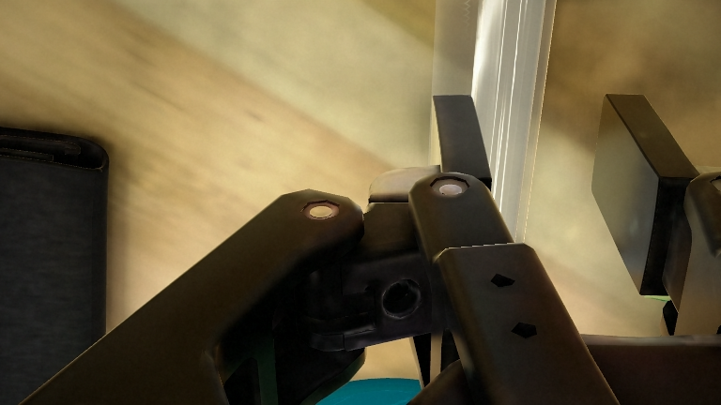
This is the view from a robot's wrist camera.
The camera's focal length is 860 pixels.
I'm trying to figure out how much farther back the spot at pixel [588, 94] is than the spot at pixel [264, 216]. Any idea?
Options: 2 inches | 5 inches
2 inches
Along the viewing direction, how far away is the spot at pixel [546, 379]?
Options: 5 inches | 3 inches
3 inches
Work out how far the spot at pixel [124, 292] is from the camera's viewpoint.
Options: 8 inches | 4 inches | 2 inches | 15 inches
8 inches
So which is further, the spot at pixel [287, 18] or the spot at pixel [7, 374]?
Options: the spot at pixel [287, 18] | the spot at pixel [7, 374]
the spot at pixel [7, 374]
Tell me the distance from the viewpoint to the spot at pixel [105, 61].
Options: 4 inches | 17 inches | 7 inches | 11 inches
7 inches
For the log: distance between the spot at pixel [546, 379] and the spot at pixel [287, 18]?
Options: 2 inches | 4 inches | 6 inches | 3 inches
4 inches
